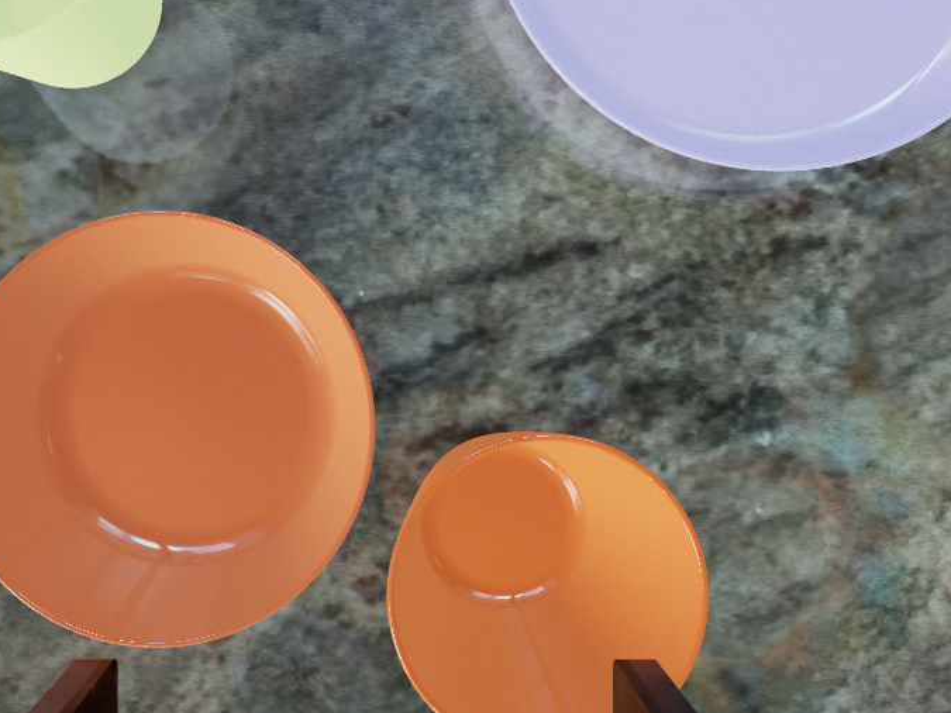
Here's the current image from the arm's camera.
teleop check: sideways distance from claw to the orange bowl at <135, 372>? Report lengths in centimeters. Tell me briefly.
7.8 cm left or so.
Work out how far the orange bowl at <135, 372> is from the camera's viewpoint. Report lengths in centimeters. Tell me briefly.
About 30.4 cm from the camera.
